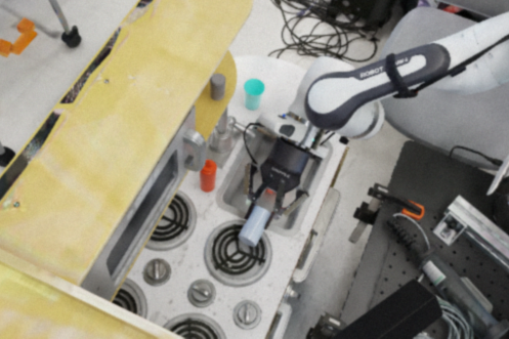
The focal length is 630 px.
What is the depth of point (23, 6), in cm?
225.2
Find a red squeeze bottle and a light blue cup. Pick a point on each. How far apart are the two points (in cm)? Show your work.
Red squeeze bottle: pixel (209, 177), depth ~ 125.9 cm
Light blue cup: pixel (254, 235), depth ~ 119.7 cm
Offset across the image ~ 13.6 cm
Depth offset = 125.9 - 119.7 = 6.2 cm
Distance = sqrt(offset across the image**2 + depth offset**2) = sqrt(13.6**2 + 6.2**2) = 14.9 cm
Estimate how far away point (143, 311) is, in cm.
115.6
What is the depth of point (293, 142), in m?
1.19
